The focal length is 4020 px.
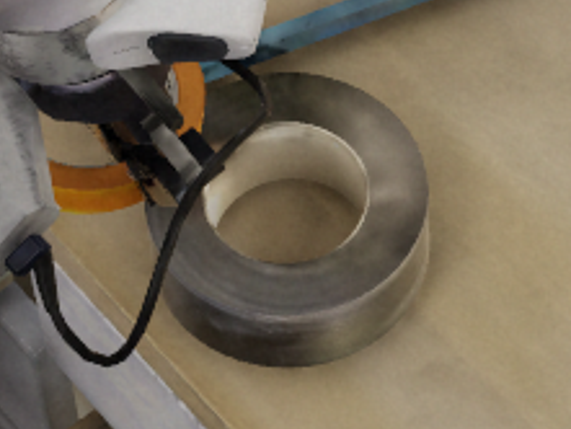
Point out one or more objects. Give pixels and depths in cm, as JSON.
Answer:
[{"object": "blue rod", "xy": [308, 27], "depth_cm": 194.2}, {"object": "grey tape roll", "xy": [207, 277], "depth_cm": 184.1}]

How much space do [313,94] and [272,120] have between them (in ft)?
0.077

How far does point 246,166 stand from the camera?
6.241ft

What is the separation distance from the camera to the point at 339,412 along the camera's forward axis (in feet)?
6.102

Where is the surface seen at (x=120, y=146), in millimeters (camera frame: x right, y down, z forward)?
(-72, -30, 1742)

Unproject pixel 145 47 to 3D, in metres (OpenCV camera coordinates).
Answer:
(-0.056, -0.067, 1.623)

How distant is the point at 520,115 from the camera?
1933mm

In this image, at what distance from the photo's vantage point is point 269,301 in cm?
183.3

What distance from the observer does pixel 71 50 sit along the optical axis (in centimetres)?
161.5

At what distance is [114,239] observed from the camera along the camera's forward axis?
1.911 meters

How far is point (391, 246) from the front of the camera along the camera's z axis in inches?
72.64

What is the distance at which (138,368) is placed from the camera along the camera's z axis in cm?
194.7

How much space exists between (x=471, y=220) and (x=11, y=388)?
379mm
